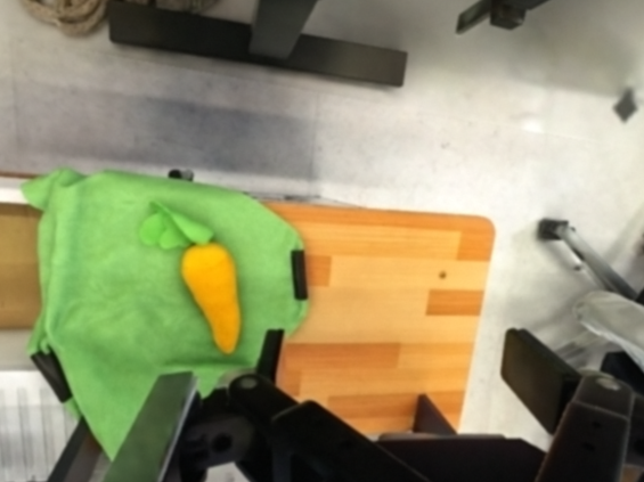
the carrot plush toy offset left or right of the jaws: left 12.2 centimetres
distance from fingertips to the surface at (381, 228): 22.7 centimetres
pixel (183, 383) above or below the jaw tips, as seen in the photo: below
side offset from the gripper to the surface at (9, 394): left 30.4 centimetres
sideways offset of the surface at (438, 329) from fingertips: right 10.1 centimetres
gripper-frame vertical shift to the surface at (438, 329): down 10.5 centimetres
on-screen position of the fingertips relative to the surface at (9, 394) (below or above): above
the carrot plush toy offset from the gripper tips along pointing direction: 14.9 centimetres
